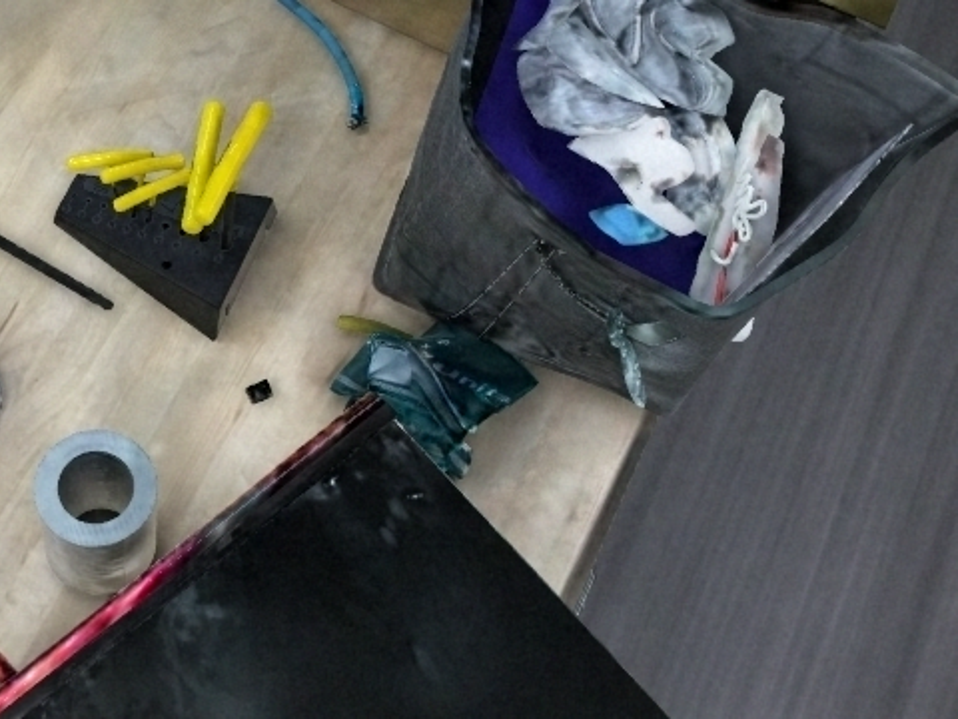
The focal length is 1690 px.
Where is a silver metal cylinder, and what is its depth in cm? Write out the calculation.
Location: (102, 550)
Opposite edges: (38, 512), (157, 512)
Span in pixels = 157 - 38 = 119 px
Real span ~ 9.7 cm
Depth = focal length * real span / span in pixels = 1690 * 9.7 / 119 = 137.8 cm
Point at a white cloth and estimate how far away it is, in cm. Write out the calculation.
Location: (629, 162)
Opposite edges: (624, 194), (673, 140)
Span in pixels = sqrt((673 - 624)**2 + (194 - 140)**2) = 73 px
Real span ~ 6.2 cm
Depth = focal length * real span / span in pixels = 1690 * 6.2 / 73 = 143.5 cm
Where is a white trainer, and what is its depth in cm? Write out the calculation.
Location: (737, 226)
Opposite edges: (722, 192), (778, 210)
Span in pixels = sqrt((778 - 722)**2 + (210 - 192)**2) = 59 px
Real span ~ 5.3 cm
Depth = focal length * real span / span in pixels = 1690 * 5.3 / 59 = 151.8 cm
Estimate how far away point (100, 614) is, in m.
1.204
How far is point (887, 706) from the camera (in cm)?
244.3
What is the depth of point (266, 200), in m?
1.620
